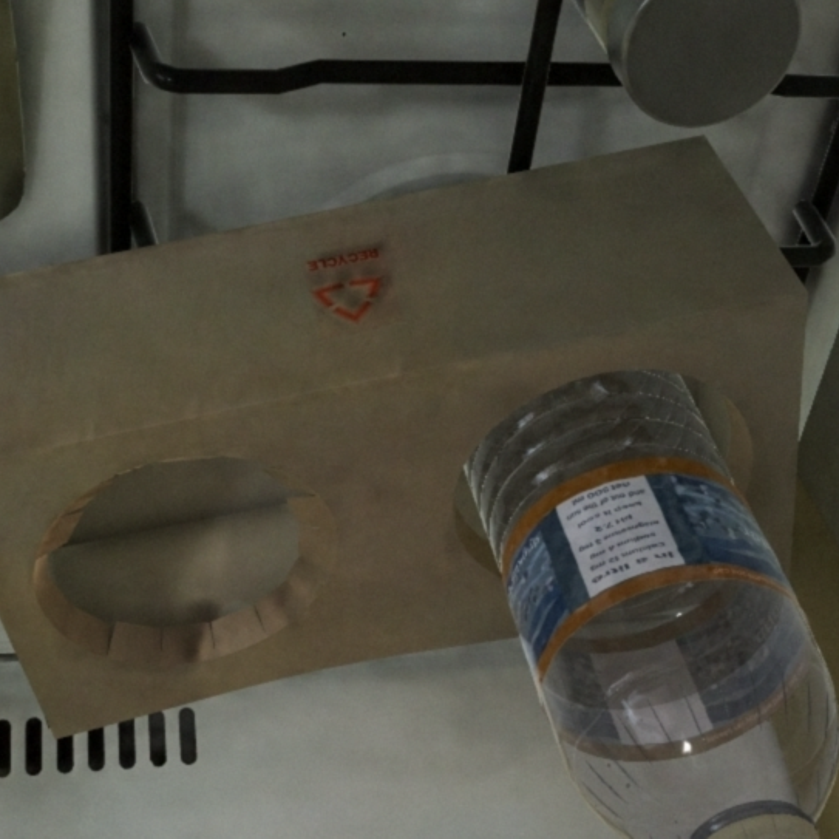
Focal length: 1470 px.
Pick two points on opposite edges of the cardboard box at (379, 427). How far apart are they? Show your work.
Actual size ~ 12.9 cm
Edge pixels: (335, 208), (424, 651)
Size in pixels = sqrt((424 - 335)**2 + (651 - 208)**2) = 452 px
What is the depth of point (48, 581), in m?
0.394
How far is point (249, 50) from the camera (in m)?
0.438
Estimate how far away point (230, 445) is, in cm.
36.1
